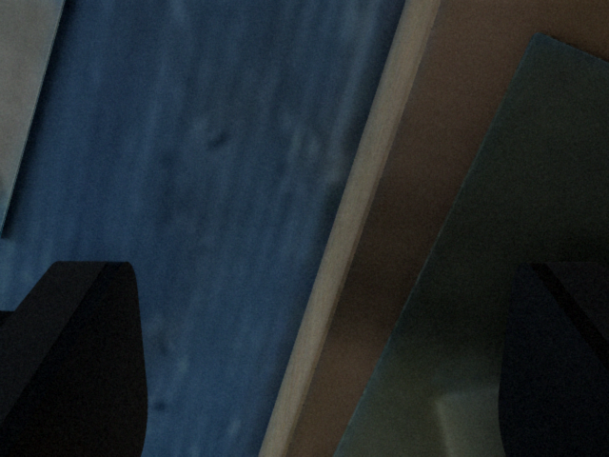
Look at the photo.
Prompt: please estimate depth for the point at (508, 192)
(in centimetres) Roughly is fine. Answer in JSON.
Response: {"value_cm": 9}

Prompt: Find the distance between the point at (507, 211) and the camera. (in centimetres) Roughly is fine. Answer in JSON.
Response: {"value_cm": 9}

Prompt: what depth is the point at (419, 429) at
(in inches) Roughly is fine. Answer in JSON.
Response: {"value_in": 4}

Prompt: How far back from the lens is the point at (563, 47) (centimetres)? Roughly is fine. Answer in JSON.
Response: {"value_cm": 9}

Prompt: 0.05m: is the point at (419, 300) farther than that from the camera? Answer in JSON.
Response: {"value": true}

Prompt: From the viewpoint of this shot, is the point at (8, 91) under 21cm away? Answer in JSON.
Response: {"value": true}

